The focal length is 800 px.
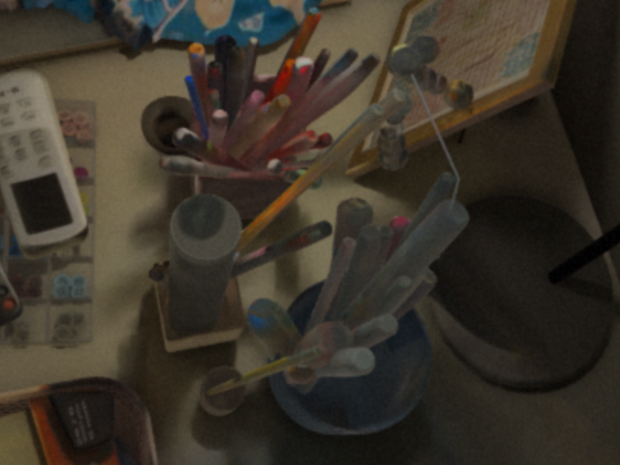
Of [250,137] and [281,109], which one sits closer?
[281,109]

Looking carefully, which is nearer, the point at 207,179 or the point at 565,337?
the point at 207,179

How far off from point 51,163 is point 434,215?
30.0 centimetres

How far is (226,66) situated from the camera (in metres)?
0.548

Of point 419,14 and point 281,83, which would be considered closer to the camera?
point 281,83

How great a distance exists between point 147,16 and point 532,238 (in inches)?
14.35

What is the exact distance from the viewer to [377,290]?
484 millimetres

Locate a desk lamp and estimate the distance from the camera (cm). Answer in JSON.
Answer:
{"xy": [511, 287], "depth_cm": 64.9}

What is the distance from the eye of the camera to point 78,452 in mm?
539

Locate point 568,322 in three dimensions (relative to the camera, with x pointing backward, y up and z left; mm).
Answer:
(-651, -74, -212)

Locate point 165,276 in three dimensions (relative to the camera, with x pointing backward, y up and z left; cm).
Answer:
(-49.6, -2.8, 9.0)

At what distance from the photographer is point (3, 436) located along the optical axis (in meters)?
0.547

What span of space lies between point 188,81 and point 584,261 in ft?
1.077

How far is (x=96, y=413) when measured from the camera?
1.788 feet

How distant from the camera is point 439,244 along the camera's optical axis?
43.8cm

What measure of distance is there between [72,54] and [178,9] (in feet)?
0.307

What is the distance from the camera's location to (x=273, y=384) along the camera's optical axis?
1.923 ft

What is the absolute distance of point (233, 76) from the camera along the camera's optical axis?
0.537 meters
